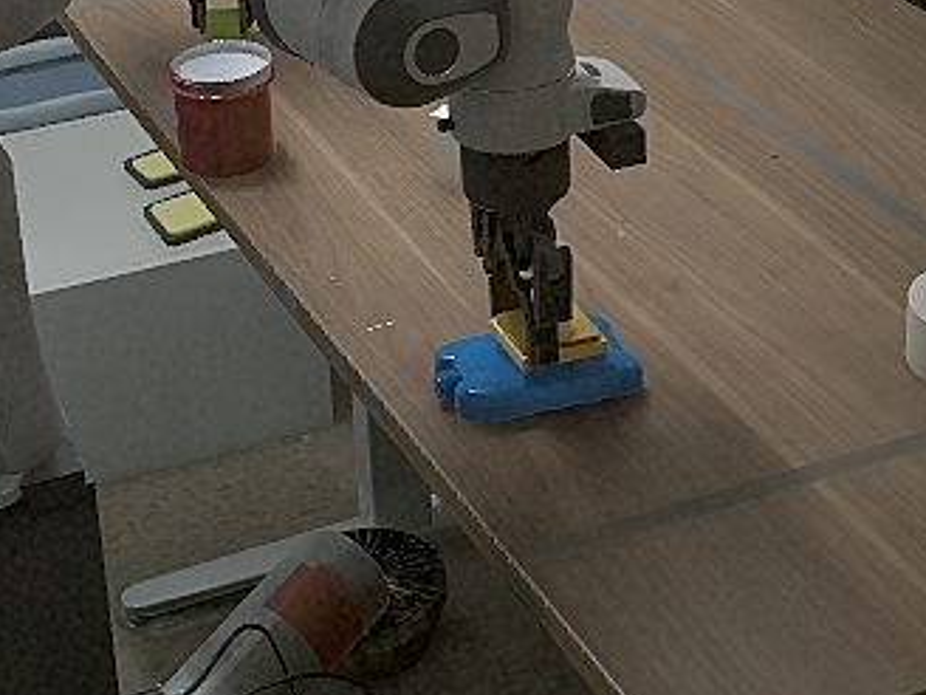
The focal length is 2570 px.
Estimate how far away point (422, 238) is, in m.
2.059
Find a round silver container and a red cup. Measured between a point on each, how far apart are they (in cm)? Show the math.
Round silver container: pixel (221, 74), depth ≈ 217.5 cm
Red cup: pixel (227, 120), depth ≈ 215.2 cm
Gap in the image plane ≈ 3.9 cm
Depth gap = 217.5 − 215.2 = 2.3 cm
Straight-line distance = √(gap in the image plane² + depth gap²) = √(3.9² + 2.3²) = 4.5 cm
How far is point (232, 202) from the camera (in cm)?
214.1
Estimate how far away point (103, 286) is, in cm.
323.8
